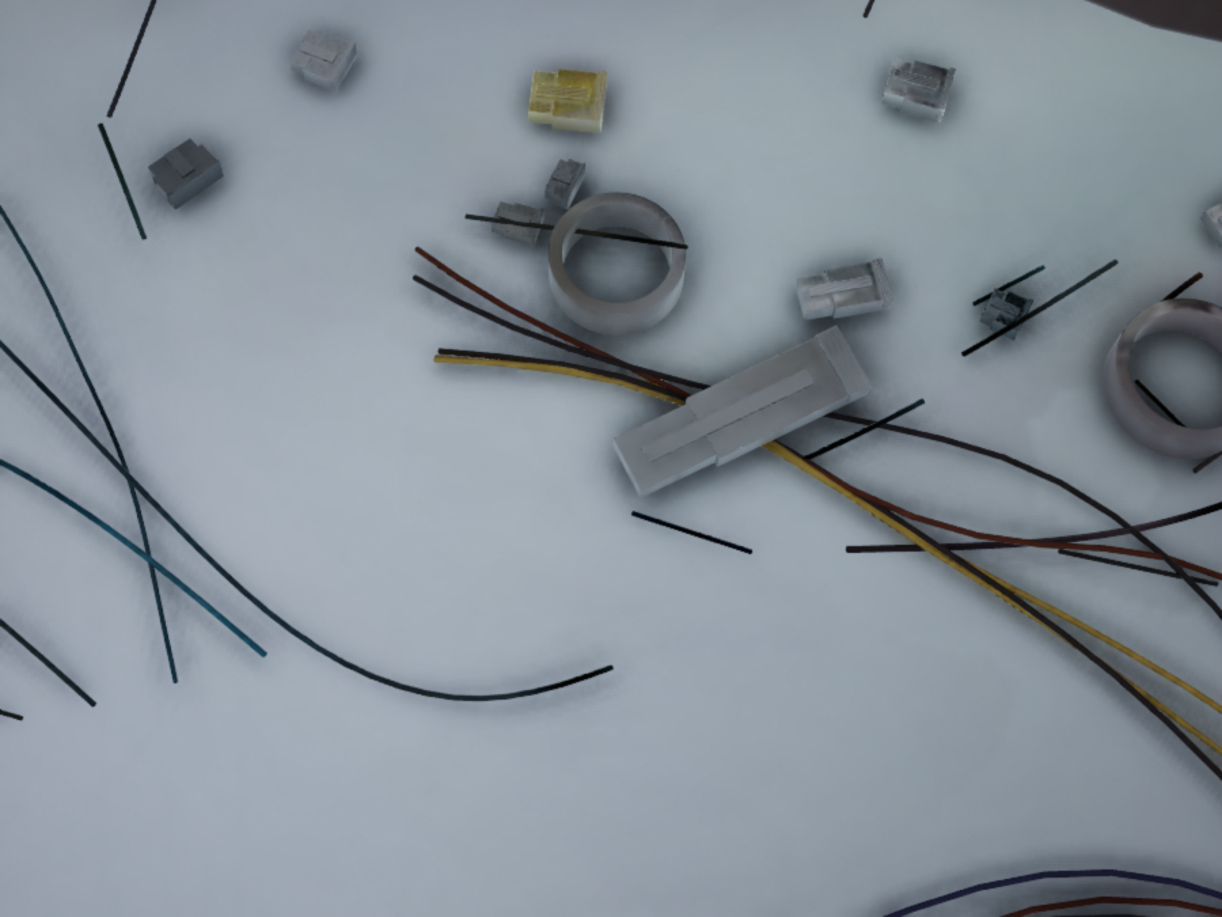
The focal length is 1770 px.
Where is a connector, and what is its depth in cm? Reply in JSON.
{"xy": [789, 383], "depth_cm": 56.1}
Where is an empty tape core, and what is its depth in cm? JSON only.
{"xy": [621, 205], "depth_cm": 58.2}
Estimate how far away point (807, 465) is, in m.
0.563
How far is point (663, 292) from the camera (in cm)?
56.9
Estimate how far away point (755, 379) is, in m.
0.562
